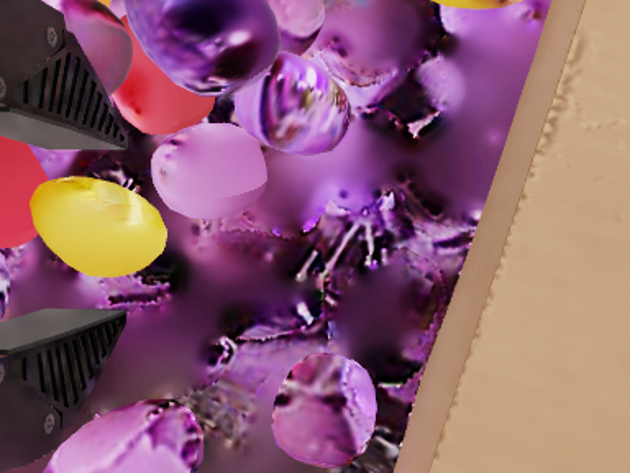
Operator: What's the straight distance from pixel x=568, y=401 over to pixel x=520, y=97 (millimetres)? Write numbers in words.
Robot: one hundred twenty-seven millimetres
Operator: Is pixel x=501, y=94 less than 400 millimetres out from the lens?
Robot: yes
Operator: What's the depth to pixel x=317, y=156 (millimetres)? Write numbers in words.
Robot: two hundred thirty-two millimetres
